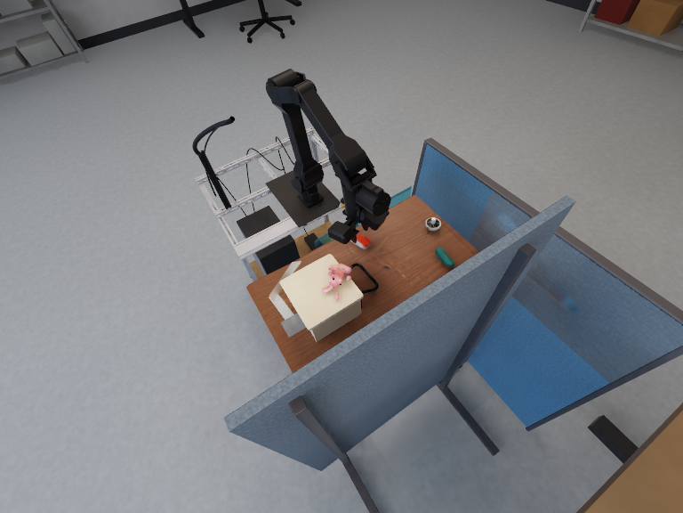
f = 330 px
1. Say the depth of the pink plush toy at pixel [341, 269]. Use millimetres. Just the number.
781
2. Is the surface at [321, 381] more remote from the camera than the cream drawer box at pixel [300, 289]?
Nope
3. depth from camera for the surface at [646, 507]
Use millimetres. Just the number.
578
